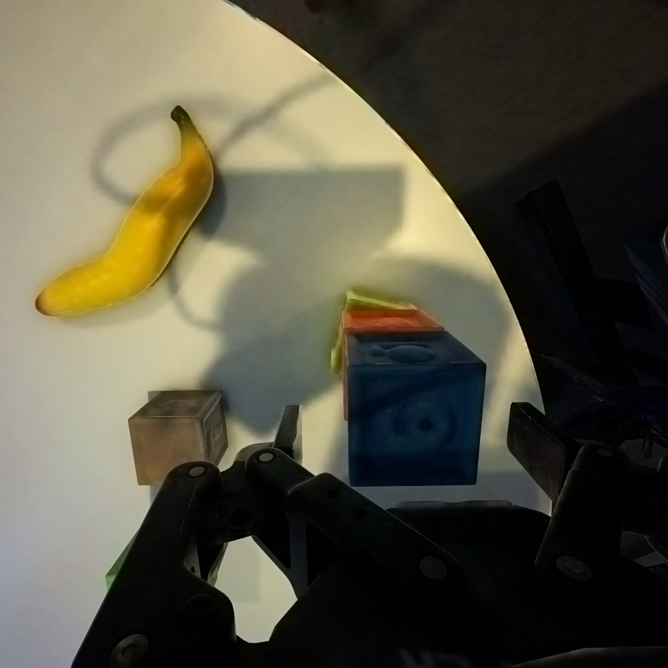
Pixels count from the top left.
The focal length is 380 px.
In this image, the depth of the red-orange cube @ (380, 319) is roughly 8.9 in.
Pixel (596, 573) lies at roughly 2.6 in from the camera.
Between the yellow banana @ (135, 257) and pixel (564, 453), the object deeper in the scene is the yellow banana @ (135, 257).
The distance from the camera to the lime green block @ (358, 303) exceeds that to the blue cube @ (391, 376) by 3.9 in.
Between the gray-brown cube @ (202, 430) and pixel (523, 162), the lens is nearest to the gray-brown cube @ (202, 430).
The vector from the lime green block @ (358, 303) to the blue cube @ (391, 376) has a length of 4.2 in.
